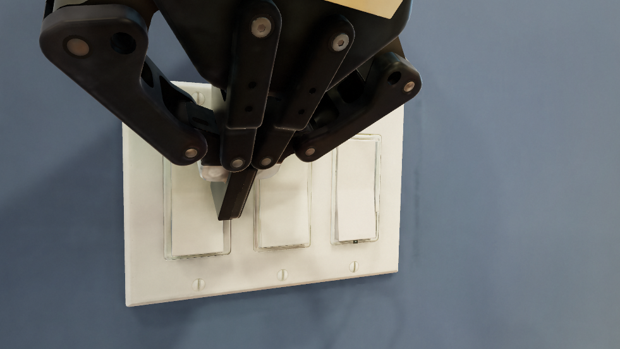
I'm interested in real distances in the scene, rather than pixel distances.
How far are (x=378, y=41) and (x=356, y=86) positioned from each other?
0.038m

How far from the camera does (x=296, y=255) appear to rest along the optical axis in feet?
0.659

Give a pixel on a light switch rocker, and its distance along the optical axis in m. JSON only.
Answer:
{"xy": [357, 188], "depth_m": 0.209}

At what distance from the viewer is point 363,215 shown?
0.210 meters

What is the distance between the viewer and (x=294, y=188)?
196 mm

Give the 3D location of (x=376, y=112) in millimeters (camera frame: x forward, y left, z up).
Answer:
(141, -27, 25)

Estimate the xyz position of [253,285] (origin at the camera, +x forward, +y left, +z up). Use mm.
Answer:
(193, 31, -62)

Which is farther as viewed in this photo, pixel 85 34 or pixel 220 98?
pixel 220 98

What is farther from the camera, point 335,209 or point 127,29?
point 335,209

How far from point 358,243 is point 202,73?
146 mm

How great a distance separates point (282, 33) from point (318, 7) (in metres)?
0.013

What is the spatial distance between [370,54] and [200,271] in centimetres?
13.7

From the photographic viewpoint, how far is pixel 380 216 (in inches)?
8.62

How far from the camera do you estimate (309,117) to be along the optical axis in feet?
0.405

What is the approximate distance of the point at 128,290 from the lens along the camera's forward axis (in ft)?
0.562

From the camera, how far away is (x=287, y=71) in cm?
11.3

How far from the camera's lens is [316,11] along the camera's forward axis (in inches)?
3.94

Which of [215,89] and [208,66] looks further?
[215,89]
